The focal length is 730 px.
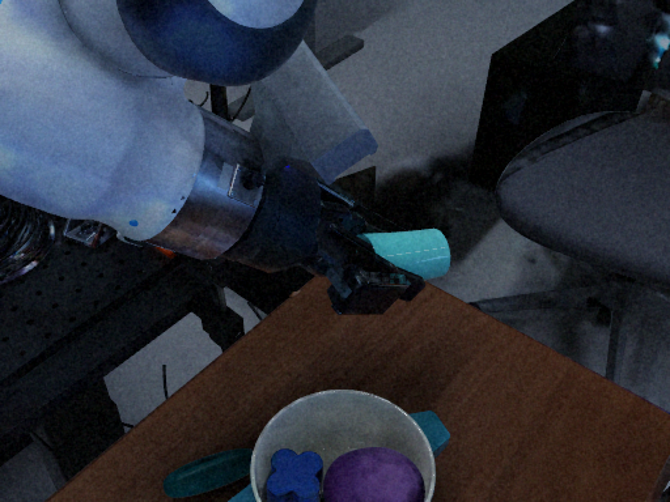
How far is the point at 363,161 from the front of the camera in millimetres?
2170

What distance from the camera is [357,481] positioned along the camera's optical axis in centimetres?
47.9

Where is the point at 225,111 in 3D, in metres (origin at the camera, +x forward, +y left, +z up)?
(0.887, 0.133, 0.170)

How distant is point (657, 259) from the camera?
3.699ft

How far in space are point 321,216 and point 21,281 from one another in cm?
33.7

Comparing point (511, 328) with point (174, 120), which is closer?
point (174, 120)

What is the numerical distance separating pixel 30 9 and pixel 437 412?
414 mm

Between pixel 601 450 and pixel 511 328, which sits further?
pixel 511 328

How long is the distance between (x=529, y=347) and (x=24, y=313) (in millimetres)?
452

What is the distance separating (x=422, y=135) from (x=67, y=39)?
1.98 m

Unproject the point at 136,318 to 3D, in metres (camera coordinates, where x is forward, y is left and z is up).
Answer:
(0.666, 0.181, -0.062)

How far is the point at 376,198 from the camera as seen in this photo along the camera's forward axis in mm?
2037

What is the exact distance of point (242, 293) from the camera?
170.6 centimetres

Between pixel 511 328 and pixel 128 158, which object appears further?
pixel 511 328

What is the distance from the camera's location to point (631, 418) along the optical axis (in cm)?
59.0

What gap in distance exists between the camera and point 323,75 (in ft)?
1.41

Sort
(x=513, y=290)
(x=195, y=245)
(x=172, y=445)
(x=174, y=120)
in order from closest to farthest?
(x=174, y=120)
(x=195, y=245)
(x=172, y=445)
(x=513, y=290)

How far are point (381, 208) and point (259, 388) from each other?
1429mm

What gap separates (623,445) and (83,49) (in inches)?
18.96

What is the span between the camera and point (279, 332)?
0.65m

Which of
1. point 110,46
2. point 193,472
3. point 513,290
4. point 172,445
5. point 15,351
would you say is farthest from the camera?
point 513,290

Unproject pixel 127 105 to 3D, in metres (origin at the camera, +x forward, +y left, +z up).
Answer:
(0.371, 0.106, 0.074)

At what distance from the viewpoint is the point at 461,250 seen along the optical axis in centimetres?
188.1
